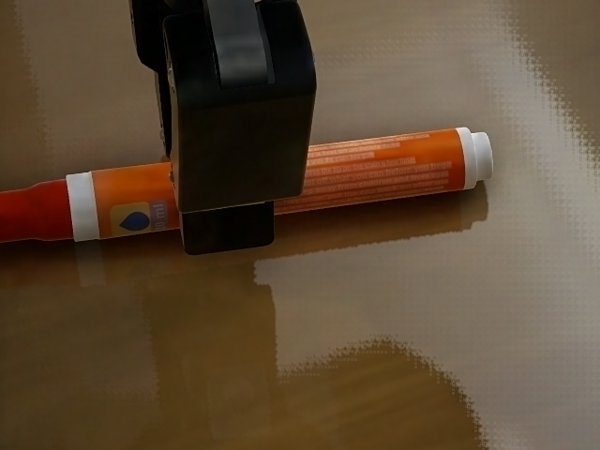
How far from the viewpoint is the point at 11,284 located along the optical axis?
489 millimetres

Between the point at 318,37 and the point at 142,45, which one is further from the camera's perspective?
the point at 318,37

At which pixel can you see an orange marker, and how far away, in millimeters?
(416,158), 496 millimeters

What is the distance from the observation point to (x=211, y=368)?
0.473m

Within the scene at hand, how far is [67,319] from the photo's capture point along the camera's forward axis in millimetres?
482

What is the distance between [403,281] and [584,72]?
0.288 ft

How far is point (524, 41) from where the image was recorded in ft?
1.784

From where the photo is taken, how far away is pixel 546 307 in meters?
0.485

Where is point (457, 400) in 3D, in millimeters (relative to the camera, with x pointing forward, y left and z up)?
(467, -37, -41)

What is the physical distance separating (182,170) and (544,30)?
0.567ft

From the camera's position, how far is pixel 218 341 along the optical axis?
1.569ft

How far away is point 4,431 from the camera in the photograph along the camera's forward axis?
46.1cm

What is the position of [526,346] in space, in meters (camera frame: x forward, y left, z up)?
(0.477, -0.054, -0.029)

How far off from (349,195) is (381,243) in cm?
1.4

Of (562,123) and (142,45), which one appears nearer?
(142,45)

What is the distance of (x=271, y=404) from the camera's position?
18.36 inches

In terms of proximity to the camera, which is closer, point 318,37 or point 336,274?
point 336,274

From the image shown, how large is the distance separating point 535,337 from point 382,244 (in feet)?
0.152
